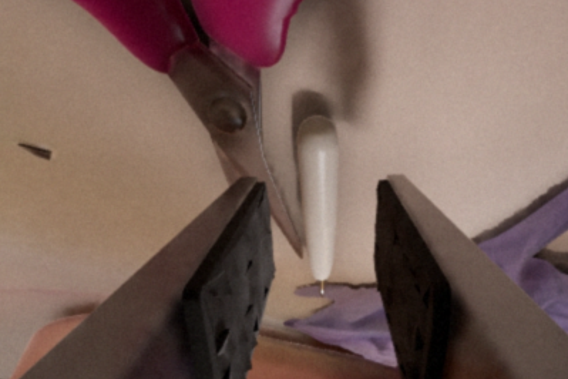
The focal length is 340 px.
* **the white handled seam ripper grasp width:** 11 millimeters
